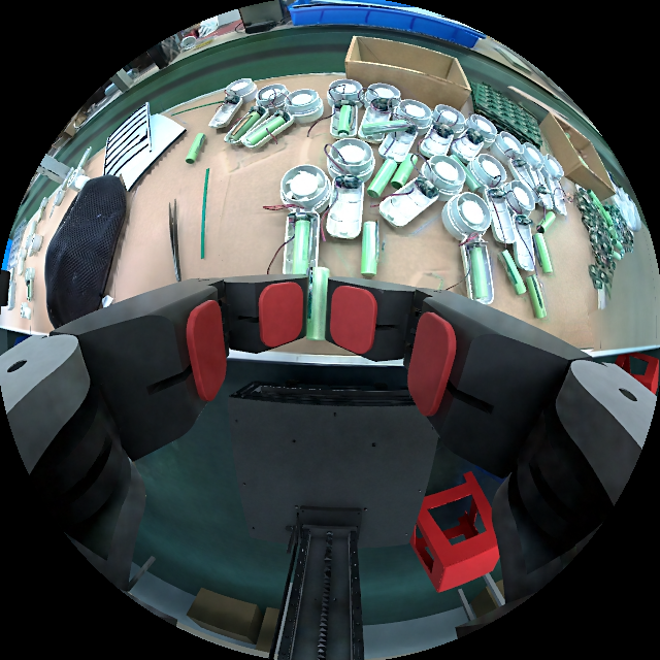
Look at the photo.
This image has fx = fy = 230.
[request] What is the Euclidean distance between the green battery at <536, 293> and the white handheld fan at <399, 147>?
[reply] About 223 mm.
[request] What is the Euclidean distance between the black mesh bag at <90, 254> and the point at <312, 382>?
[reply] About 826 mm.
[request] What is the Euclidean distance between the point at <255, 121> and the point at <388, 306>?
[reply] About 291 mm.
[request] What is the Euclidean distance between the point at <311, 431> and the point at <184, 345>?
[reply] About 487 mm.
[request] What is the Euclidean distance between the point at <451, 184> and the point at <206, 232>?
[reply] About 253 mm.
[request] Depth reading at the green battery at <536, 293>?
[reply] About 180 mm.
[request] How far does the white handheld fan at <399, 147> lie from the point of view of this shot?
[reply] About 194 mm.
